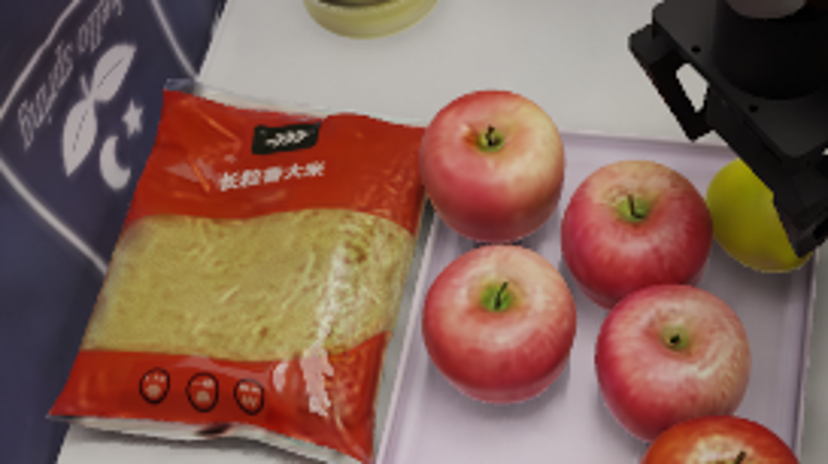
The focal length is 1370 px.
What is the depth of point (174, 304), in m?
0.74
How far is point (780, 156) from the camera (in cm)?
57.0
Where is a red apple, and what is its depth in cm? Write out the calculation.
Position in the image: (492, 301)
Edge pixels: (498, 245), (498, 402)
Size in pixels = 402 - 245 = 157 px
Physical size ≈ 8.1 cm
Depth = focal length × physical size / size in pixels = 1370 × 8.1 / 157 = 70.7 cm
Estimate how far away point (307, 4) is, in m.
0.86
